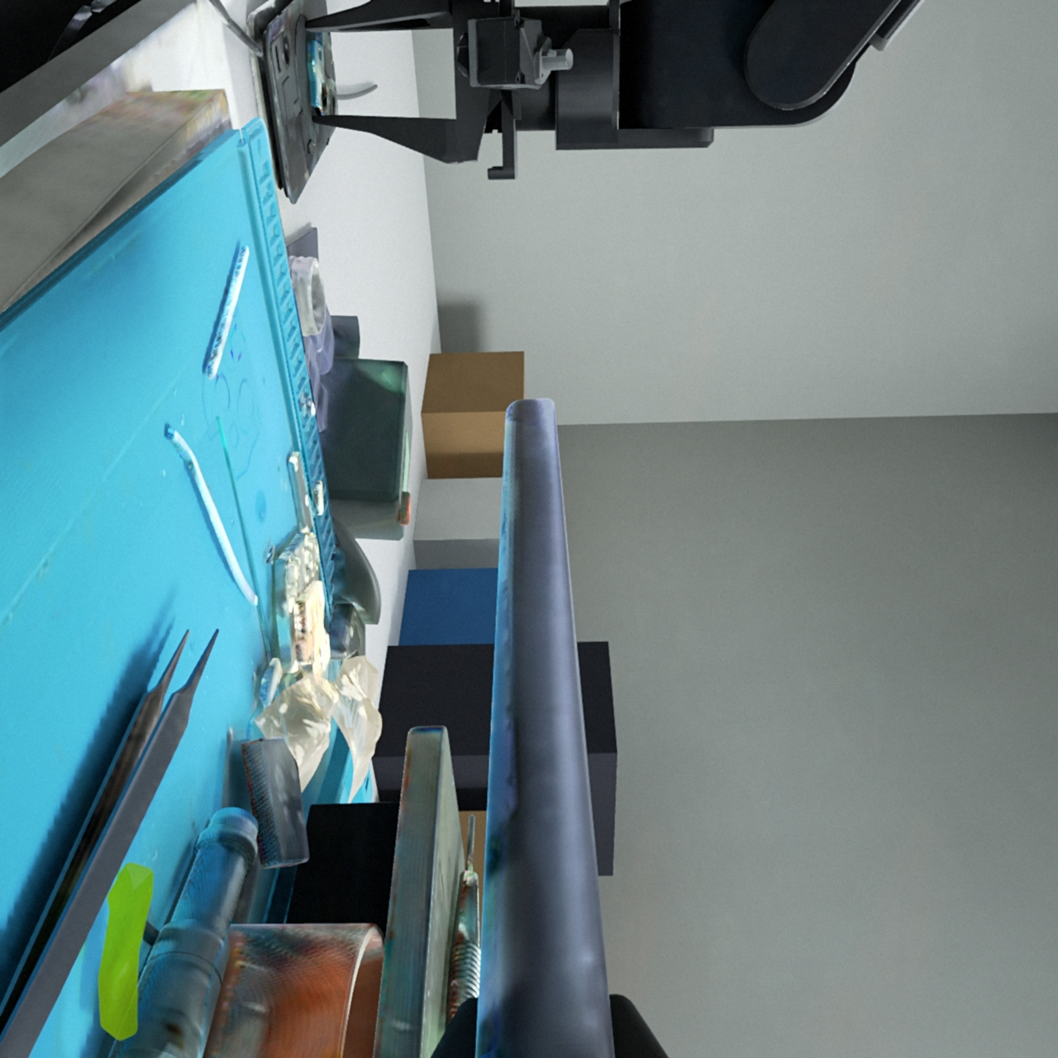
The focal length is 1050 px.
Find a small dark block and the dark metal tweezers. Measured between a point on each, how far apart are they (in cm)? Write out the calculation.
Small dark block: pixel (286, 833), depth ≈ 29.3 cm
Dark metal tweezers: pixel (68, 897), depth ≈ 19.0 cm
Gap in the image plane ≈ 2.4 cm
Depth gap = 29.3 − 19.0 = 10.3 cm
Straight-line distance = √(gap in the image plane² + depth gap²) = √(2.4² + 10.3²) = 10.6 cm
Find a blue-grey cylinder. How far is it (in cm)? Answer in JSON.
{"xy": [179, 968], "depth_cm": 22.4}
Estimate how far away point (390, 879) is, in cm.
33.1
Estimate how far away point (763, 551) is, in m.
1.123
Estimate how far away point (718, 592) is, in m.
1.076
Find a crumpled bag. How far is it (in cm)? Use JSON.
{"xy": [352, 689], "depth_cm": 37.7}
